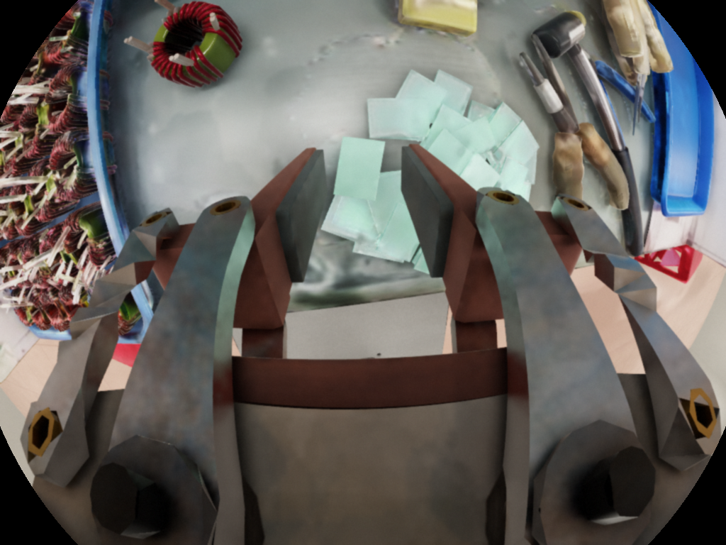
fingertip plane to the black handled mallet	2.3 inches
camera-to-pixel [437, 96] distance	5.1 inches
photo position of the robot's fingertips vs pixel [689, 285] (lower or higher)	higher
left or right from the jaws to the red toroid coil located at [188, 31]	left
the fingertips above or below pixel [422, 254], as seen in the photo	above
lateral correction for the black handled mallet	right
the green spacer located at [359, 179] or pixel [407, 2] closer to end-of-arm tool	the green spacer located at [359, 179]
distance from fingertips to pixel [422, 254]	3.3 inches
